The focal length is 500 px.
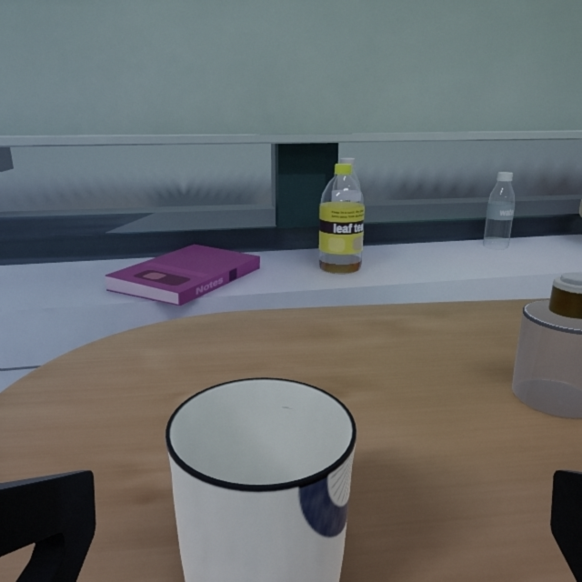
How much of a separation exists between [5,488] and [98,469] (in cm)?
28.0

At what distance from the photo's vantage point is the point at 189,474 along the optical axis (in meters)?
0.180

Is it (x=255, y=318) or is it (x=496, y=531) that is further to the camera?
(x=255, y=318)

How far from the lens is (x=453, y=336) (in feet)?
1.755

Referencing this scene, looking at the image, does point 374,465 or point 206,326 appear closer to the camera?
point 374,465

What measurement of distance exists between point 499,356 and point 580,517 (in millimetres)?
418

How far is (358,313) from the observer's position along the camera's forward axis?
0.602 meters

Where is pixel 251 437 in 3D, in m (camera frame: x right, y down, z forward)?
(-0.020, 0.075, 0.255)

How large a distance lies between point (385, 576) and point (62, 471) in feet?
0.699

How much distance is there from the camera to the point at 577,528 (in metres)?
0.099

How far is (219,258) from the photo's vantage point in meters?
0.965

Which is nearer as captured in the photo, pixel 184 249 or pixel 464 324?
pixel 464 324

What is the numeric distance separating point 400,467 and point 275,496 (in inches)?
7.12

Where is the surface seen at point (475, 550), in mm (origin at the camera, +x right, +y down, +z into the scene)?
(98, 139, 267)

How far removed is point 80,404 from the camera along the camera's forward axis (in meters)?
0.407

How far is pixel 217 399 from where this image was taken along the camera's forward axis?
240 mm

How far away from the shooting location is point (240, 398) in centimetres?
24.6
